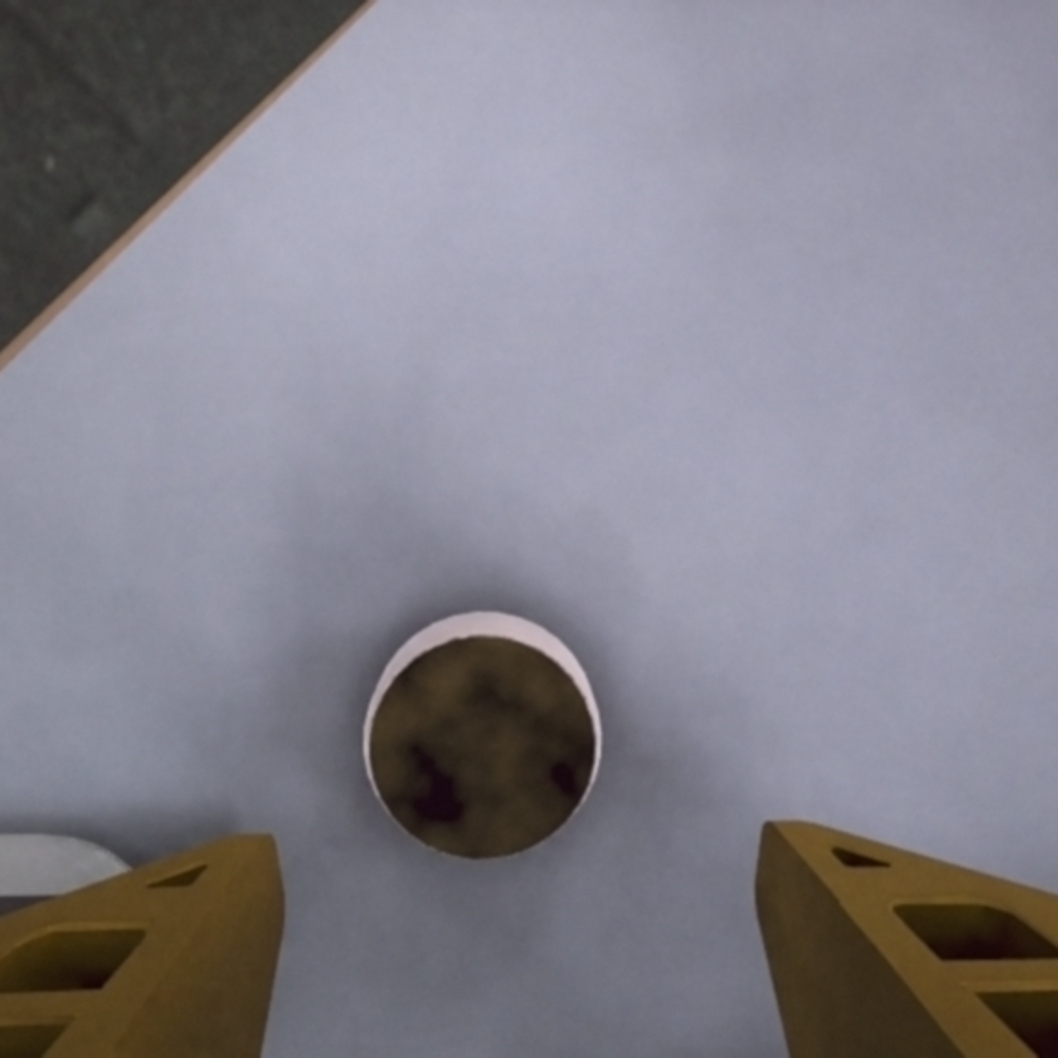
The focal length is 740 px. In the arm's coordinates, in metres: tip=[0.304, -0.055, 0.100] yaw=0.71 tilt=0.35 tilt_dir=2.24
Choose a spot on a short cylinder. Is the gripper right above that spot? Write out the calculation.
Short cylinder: at (509, 763)
Where the gripper would land: (516, 794)
Error right in the picture ≈ -0.001 m
Error up in the picture ≈ 0.005 m
Picture right, in the arm's axes = (cos(yaw), sin(yaw)) = (cos(0.71), sin(0.71)) = (0.758, 0.652)
Picture up, in the arm's axes = (-sin(yaw), cos(yaw)) = (-0.652, 0.758)
Move = error right * picture right + error up * picture up = -0.001 * (0.758, 0.652) + 0.005 * (-0.652, 0.758) = (-0.004, 0.003) m
Goal = tip + move = (0.304, -0.055) + (-0.004, 0.003) = (0.300, -0.052) m
Distance to move = sqrt((-0.004)^2 + 0.003^2) = 0.005 m
Lined up (within 0.02 m)? 0.005 < 0.02, so yes
